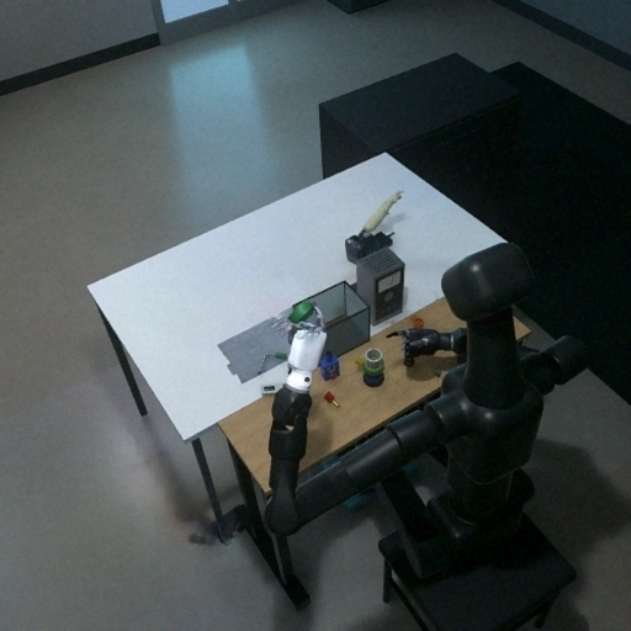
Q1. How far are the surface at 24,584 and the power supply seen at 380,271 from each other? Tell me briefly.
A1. 1.72 m or so.

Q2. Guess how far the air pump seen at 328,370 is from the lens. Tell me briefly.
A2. About 2.13 m.

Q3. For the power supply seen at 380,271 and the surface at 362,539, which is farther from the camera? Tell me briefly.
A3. The surface at 362,539 is more distant.

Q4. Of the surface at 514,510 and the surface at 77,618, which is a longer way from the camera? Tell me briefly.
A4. The more distant is the surface at 77,618.

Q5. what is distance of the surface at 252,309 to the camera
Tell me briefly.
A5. About 2.38 m.

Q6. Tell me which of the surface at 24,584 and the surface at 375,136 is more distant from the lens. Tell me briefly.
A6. The surface at 375,136 is more distant.

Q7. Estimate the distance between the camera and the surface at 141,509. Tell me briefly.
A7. The camera is 2.73 m from the surface at 141,509.

